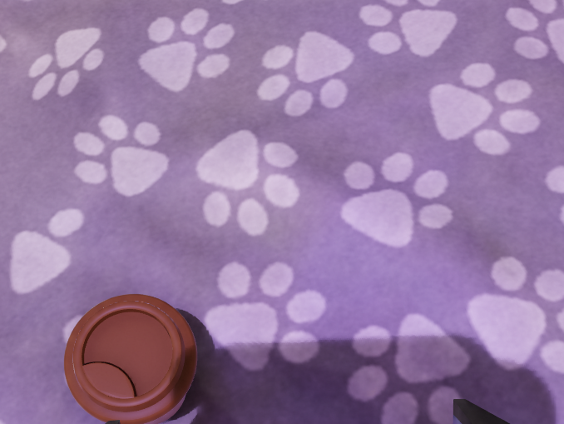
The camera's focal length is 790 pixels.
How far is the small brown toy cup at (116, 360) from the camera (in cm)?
19.6
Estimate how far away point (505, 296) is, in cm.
22.9
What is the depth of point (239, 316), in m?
0.235
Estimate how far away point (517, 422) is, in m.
0.216
